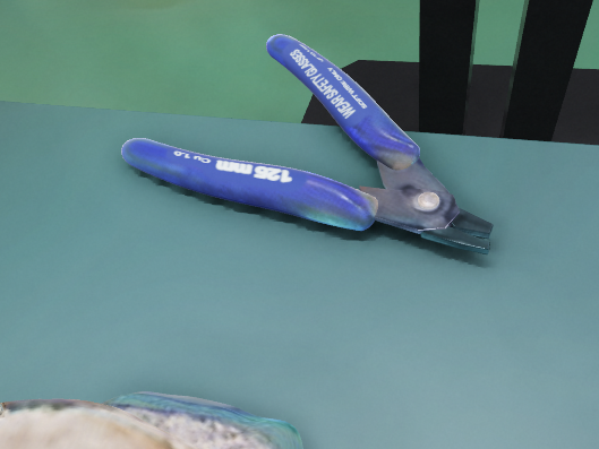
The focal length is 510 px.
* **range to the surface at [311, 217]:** 6.3 inches
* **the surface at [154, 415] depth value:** 5.1 inches
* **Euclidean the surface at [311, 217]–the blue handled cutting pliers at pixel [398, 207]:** 1.1 inches
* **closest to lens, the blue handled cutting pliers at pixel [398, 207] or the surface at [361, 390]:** the surface at [361, 390]
